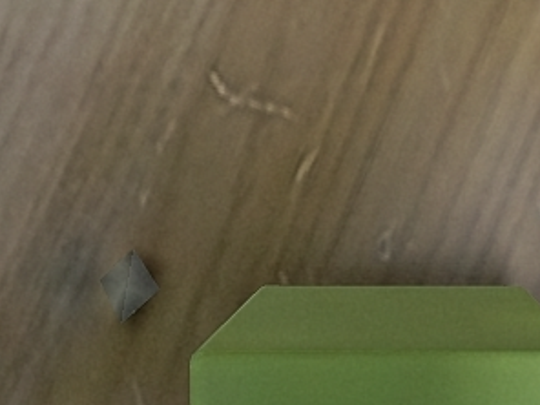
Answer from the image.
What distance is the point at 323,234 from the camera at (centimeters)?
16.0 centimeters
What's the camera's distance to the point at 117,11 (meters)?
0.163 meters
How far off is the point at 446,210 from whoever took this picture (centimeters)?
15.5 centimeters
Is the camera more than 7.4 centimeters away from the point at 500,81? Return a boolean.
True
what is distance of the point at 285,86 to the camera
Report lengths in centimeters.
15.9 centimeters
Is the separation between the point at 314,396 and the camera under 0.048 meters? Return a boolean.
False
